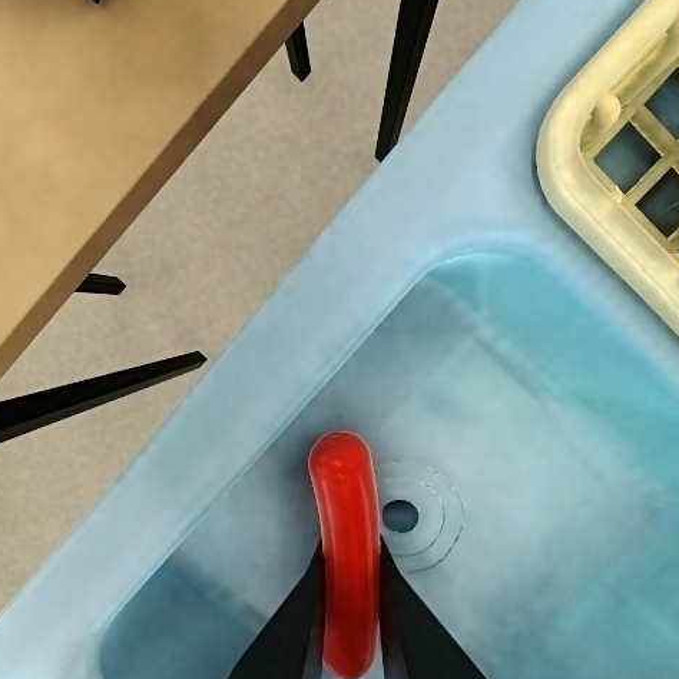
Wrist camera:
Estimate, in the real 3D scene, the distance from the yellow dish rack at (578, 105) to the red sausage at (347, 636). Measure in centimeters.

About 19.4 cm.

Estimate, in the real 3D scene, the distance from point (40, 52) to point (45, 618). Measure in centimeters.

About 28.2 cm.

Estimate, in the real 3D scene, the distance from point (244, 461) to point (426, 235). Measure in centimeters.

About 8.5 cm.

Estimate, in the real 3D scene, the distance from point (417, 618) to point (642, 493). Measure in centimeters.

About 12.4 cm.

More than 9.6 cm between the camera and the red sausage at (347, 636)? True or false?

True.

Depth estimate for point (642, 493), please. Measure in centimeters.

About 14.6 cm.

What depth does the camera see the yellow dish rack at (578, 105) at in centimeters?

About 7.7 cm.

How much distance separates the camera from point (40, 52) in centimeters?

About 19.6 cm.

